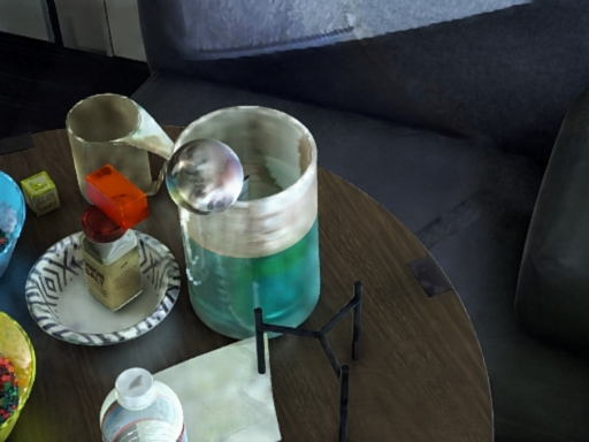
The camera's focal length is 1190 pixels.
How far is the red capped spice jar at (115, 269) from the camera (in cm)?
116.8
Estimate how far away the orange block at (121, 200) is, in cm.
113.9
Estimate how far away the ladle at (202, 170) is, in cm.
94.6
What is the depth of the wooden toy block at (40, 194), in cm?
128.4
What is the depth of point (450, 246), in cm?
211.2
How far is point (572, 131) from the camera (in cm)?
208.3
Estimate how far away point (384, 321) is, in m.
1.169
